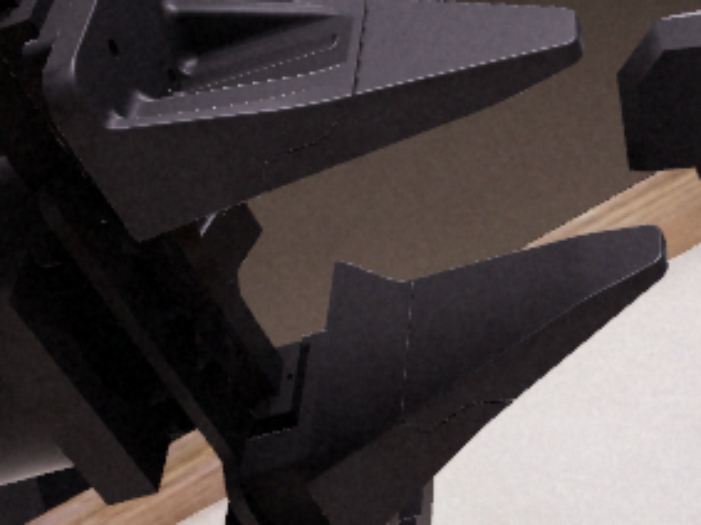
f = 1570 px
what is distance of the spot at (660, 179) to the camera
Use centimetres. Roughly is fine. Answer in JSON.
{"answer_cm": 69}

distance camera the spot at (256, 152)
Use centimetres. Roughly is fine. Answer in JSON.
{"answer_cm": 24}

Out of the spot at (697, 320) and the spot at (132, 147), which is closer in? Answer in JSON.
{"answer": "spot at (132, 147)"}

Q: distance between the spot at (660, 179) and the spot at (308, 446)? Use centimetres. Roughly is fine. Answer in JSON.
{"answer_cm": 43}

Please report the distance between the lens and the spot at (459, 283). Use centimetres. Roughly is fine. Answer in JSON.
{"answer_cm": 29}

Estimate the distance from the camera to the spot at (605, 283). Use centimetres. Roughly is fine. Answer in JSON.
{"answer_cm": 27}

